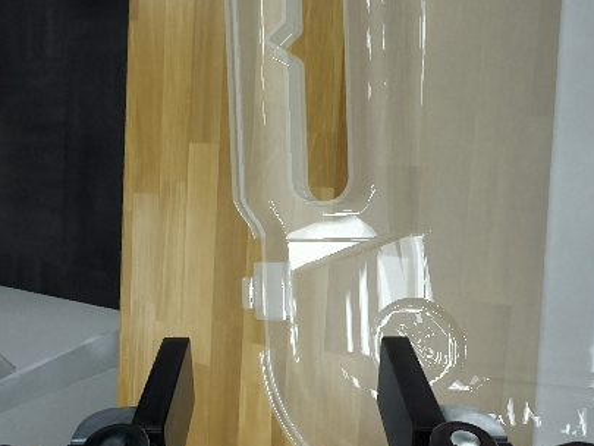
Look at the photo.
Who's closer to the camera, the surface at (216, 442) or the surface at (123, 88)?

surface at (216, 442)

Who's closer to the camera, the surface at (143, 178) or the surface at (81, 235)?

surface at (143, 178)

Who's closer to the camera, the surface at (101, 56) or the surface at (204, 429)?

surface at (204, 429)

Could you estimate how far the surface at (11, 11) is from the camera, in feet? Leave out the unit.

5.3

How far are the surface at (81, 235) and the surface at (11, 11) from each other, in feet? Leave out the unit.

2.5

